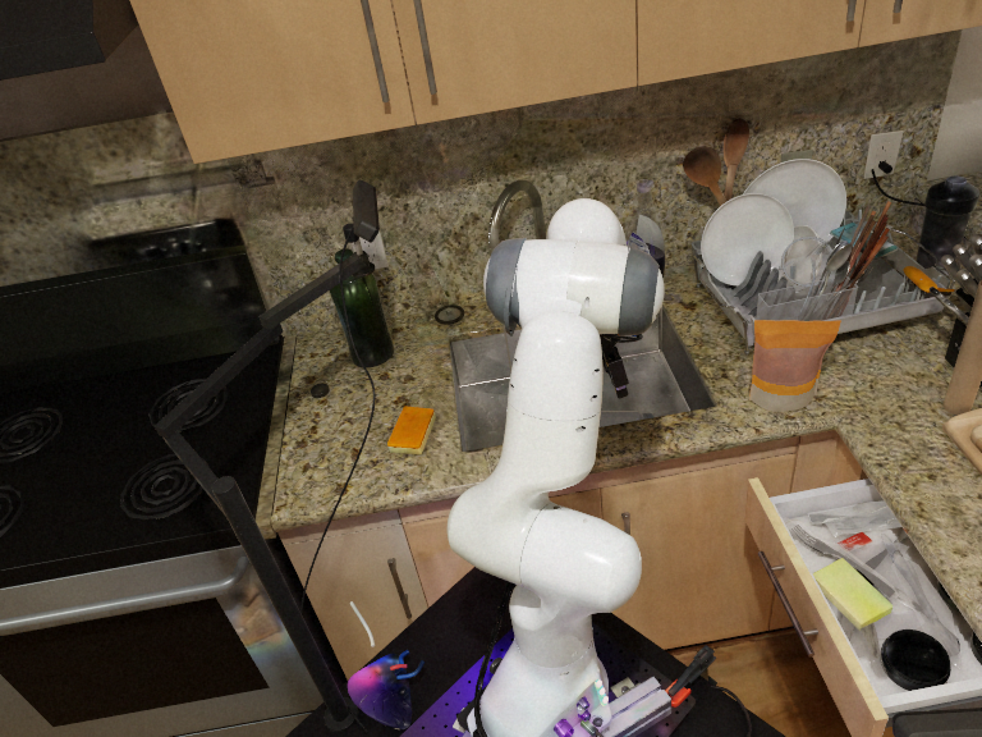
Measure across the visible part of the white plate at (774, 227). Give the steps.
Real size: about 20.9 cm
Edge pixels: (702, 254), (792, 219)
Apparent size = sqrt((792 - 702)^2 + (254 - 219)^2) = 97 px
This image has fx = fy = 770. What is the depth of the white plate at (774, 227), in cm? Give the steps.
Distance = focal length * real size / apparent size = 770 * 20.9 / 97 = 165.9 cm
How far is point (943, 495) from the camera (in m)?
1.304
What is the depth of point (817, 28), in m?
1.328
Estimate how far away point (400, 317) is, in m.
1.936
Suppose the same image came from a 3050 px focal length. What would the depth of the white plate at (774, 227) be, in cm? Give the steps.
Distance = focal length * real size / apparent size = 3050 * 20.9 / 97 = 657.2 cm
